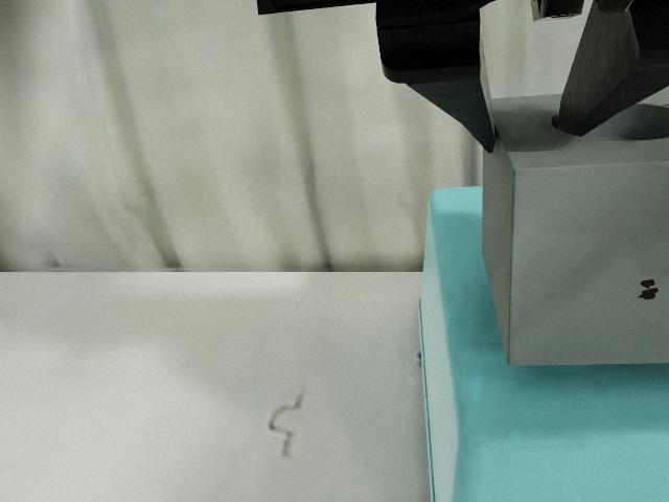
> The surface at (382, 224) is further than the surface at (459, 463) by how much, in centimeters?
Roughly 29.3cm
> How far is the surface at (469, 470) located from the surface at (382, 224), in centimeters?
Roughly 31.5cm
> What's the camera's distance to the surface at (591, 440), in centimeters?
Roughly 23.1cm
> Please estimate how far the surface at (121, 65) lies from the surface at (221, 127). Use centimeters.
Roughly 9.2cm
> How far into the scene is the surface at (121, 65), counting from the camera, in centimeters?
Roughly 51.1cm
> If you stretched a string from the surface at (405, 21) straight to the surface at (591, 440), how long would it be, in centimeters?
Roughly 15.9cm
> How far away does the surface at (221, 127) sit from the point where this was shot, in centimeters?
Roughly 51.7cm
